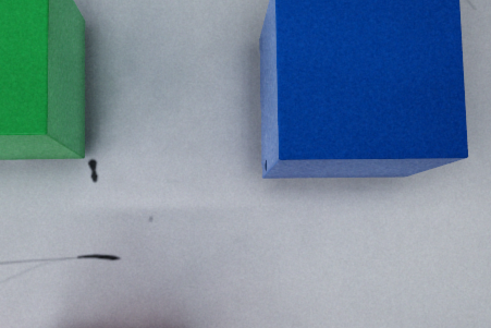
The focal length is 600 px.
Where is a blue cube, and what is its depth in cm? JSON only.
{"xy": [370, 101], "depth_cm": 15.5}
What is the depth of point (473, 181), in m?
0.205
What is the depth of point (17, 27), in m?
0.158
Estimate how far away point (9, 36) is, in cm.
15.8
